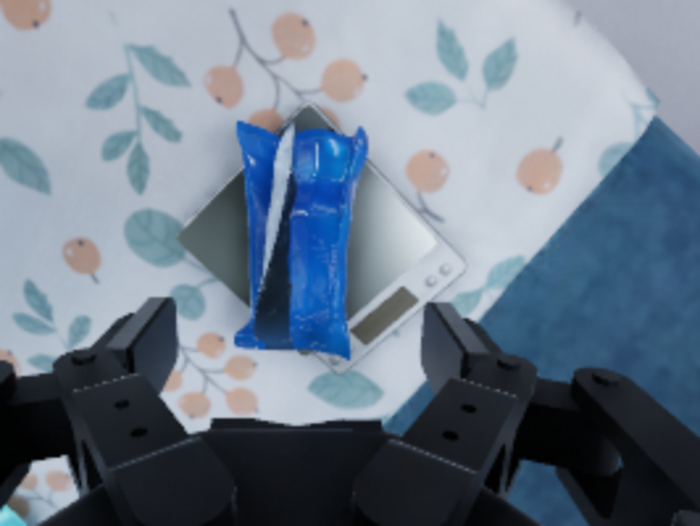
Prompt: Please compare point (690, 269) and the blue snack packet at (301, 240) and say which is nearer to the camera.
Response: the blue snack packet at (301, 240)

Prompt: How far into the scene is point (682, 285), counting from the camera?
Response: 300 millimetres

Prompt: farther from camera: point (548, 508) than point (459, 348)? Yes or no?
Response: yes

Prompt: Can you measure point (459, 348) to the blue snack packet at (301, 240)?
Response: 127 millimetres

